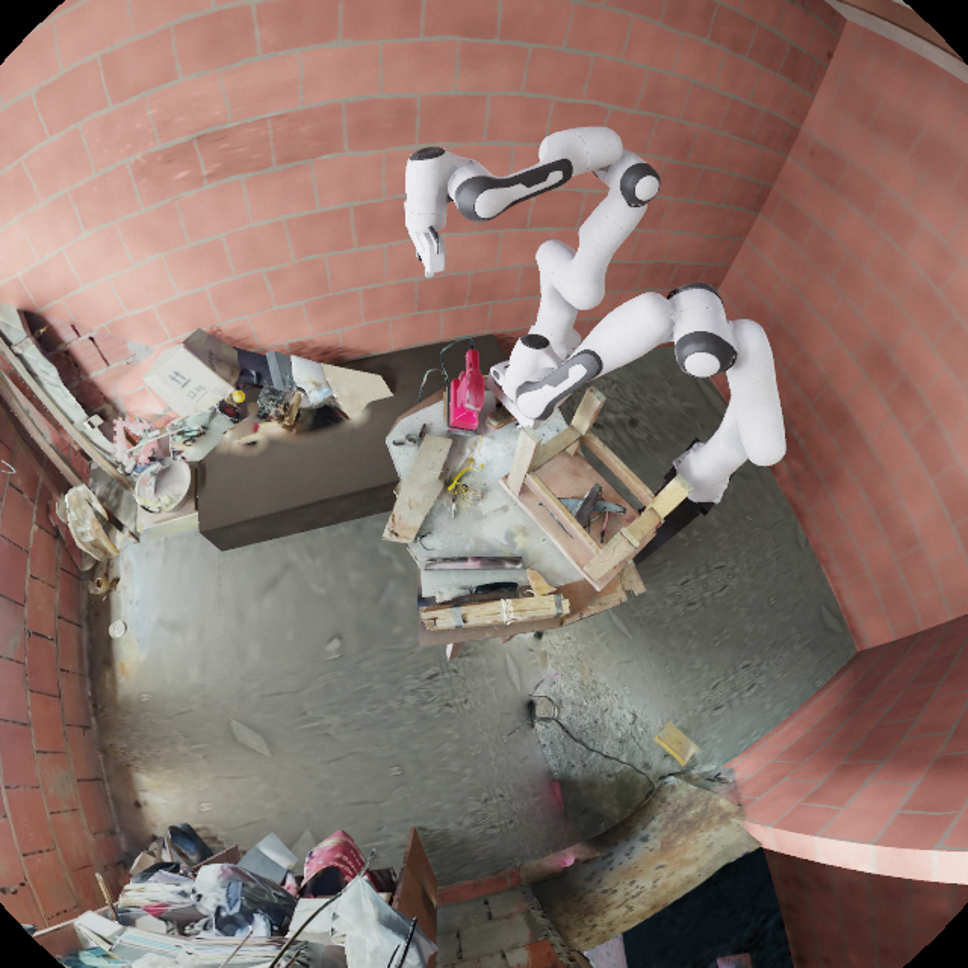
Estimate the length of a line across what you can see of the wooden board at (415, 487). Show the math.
Actual span ≈ 10.9 cm
Edges: (401, 479), (436, 500)
Apparent span = √((436 − 401)² + (500 − 479)²) = 41 px
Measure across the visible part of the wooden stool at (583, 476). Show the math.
Actual span ≈ 35.3 cm
Edges: (548, 440), (648, 542)
Apparent span = √((648 − 548)² + (542 − 440)²) = 143 px
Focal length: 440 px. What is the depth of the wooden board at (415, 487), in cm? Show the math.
Depth = focal length × actual span / apparent span = 440 × 10.9 / 41 = 117.0 cm
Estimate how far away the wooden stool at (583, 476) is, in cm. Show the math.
Depth = focal length × actual span / apparent span = 440 × 35.3 / 143 = 108.6 cm
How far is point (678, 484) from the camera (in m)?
0.912
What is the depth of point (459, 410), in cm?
116.5
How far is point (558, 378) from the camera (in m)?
0.905
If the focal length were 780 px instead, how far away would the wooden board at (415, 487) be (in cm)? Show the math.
Depth = focal length × actual span / apparent span = 780 × 10.9 / 41 = 207.4 cm
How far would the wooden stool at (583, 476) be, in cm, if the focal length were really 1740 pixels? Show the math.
Depth = focal length × actual span / apparent span = 1740 × 35.3 / 143 = 429.5 cm
